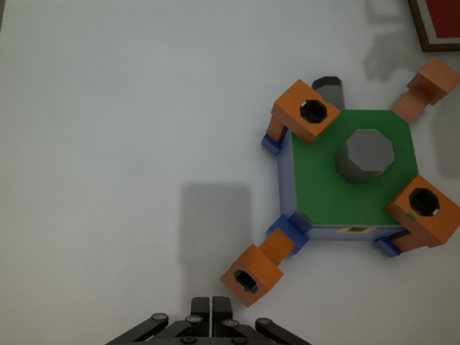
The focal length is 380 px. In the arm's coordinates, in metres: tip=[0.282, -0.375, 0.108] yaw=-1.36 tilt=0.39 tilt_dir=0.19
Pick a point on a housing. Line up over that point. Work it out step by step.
Housing: at (441, 220)
Spot straight below the gripper: (207, 310)
Error right in the picture ≈ 0.116 m
Error up in the picture ≈ 0.042 m
Picture right, in the arm's axes = (cos(yaw), sin(yaw)) = (cos(-1.36), sin(-1.36)) = (0.209, -0.978)
Picture up, in the arm's axes = (-sin(yaw), cos(yaw)) = (0.978, 0.209)
Move = error right × picture right + error up × picture up = 0.116 × (0.209, -0.978) + 0.042 × (0.978, 0.209) = (0.065, -0.105) m
Target = tip + move = (0.282, -0.375) + (0.065, -0.105) = (0.347, -0.480) m
Distance to move = √(0.065² + (-0.105)²) = 0.123 m
Lined up to begin with (within 0.02 m)? 0.123 ≥ 0.02, so no
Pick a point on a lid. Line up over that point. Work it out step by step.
Lid: at (350, 179)
Spot straight below the gripper: (207, 310)
Error right in the picture ≈ 0.078 m
Error up in the picture ≈ 0.066 m
Picture right, in the arm's axes = (cos(yaw), sin(yaw)) = (cos(-1.36), sin(-1.36)) = (0.209, -0.978)
Picture up, in the arm's axes = (-sin(yaw), cos(yaw)) = (0.978, 0.209)
Move = error right × picture right + error up × picture up = 0.078 × (0.209, -0.978) + 0.066 × (0.978, 0.209) = (0.081, -0.062) m
Target = tip + move = (0.282, -0.375) + (0.081, -0.062) = (0.363, -0.437) m
Distance to move = √(0.081² + (-0.062)²) = 0.102 m
Lined up to begin with (within 0.02 m)? 0.102 ≥ 0.02, so no
